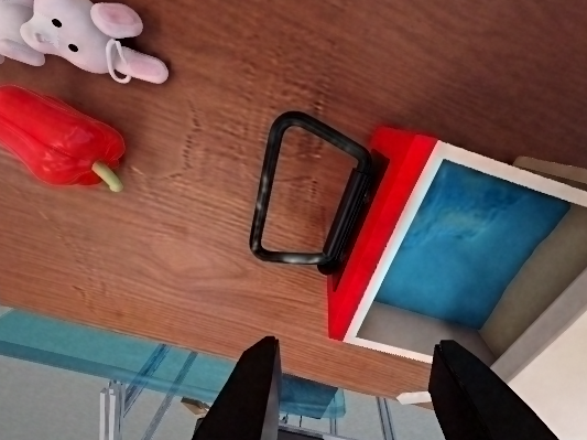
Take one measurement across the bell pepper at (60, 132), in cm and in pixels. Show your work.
Physical size ≈ 5.1 cm
Opposite edges: (37, 177), (73, 108)
Size in the image = √((73 − 37)² + (177 − 108)²) = 78 px
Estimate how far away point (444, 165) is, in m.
0.143
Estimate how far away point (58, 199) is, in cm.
19.6
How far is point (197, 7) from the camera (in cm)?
14.8
